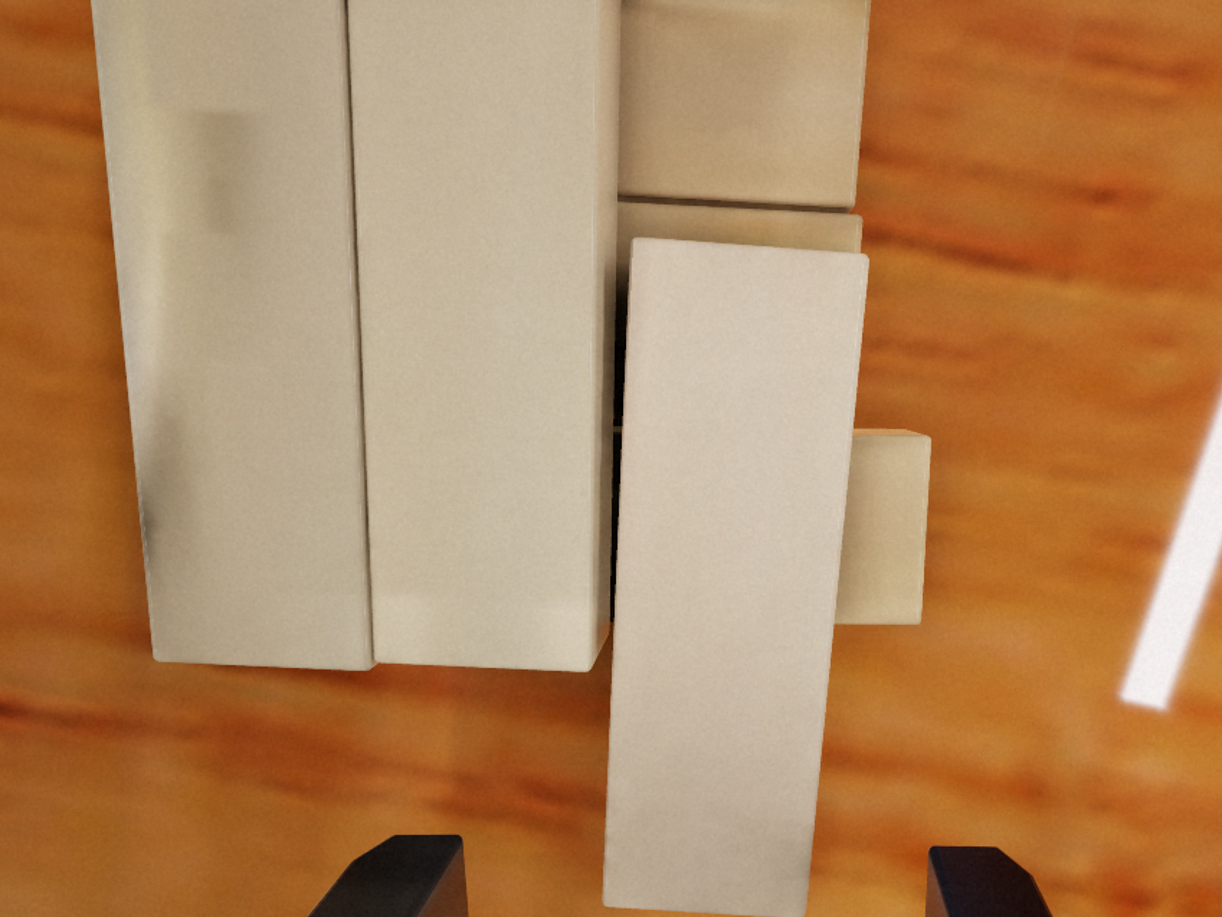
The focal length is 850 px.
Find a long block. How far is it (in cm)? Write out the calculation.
Pixel: (705, 801)
Edge pixels: (702, 912), (750, 244)
Size in pixels = √((750 - 702)² + (912 - 244)²) = 670 px
Physical size ≈ 7.4 cm
Depth = focal length · physical size / size in pixels = 850 · 7.4 / 670 = 9.4 cm
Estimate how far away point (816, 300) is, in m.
0.085
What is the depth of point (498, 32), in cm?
8.0
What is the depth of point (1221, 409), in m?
0.131
